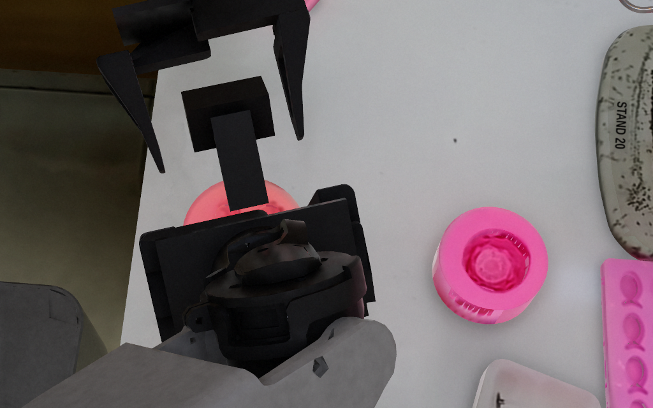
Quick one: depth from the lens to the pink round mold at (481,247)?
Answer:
about 69.1 cm
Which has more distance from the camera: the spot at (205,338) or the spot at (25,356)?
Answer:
the spot at (25,356)
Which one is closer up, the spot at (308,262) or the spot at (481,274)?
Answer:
the spot at (308,262)
